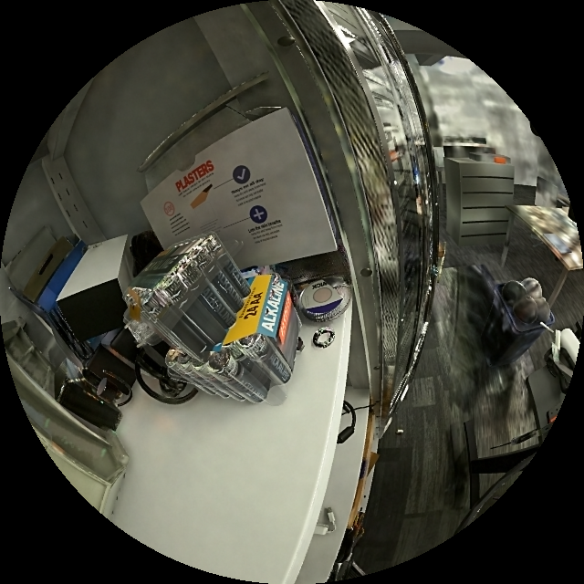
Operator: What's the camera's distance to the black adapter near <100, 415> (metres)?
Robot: about 0.116 m
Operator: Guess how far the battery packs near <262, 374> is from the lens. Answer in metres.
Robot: about 0.091 m
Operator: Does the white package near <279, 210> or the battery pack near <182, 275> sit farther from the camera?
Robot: the white package
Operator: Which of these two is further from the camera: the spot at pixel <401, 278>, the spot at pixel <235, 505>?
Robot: the spot at pixel <401, 278>
